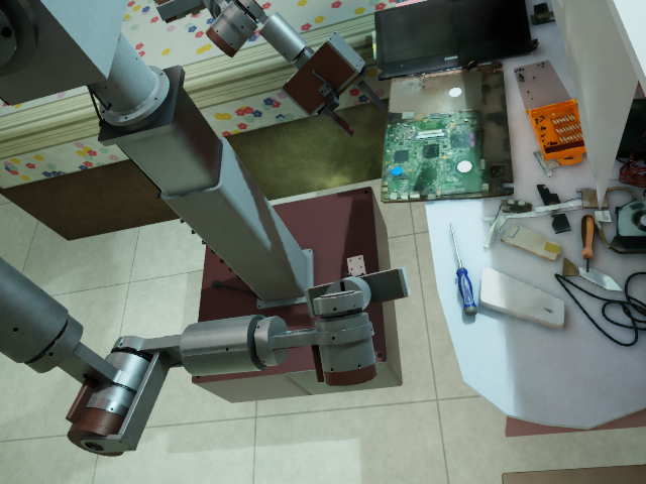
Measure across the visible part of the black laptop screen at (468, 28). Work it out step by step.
Actual size ≈ 37.1 cm
Opposite edges: (373, 45), (527, 19)
Size in the image = √((527 - 373)² + (45 - 19)²) = 156 px
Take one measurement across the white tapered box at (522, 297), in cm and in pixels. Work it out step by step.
Actual size ≈ 5.8 cm
Opposite edges: (516, 316), (527, 285)
Size in the image = √((527 - 516)² + (316 - 285)²) = 33 px
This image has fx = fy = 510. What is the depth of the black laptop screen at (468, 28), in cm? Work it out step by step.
Depth = focal length · actual size / size in the image = 510 · 37.1 / 156 = 121.3 cm
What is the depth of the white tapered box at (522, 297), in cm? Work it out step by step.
Depth = focal length · actual size / size in the image = 510 · 5.8 / 33 = 89.6 cm
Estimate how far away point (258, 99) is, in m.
1.67
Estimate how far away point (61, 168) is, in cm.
194.6
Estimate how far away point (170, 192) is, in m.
1.07
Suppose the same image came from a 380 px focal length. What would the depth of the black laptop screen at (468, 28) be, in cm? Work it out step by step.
Depth = focal length · actual size / size in the image = 380 · 37.1 / 156 = 90.4 cm
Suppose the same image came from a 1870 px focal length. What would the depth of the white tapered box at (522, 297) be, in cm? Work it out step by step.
Depth = focal length · actual size / size in the image = 1870 · 5.8 / 33 = 328.7 cm
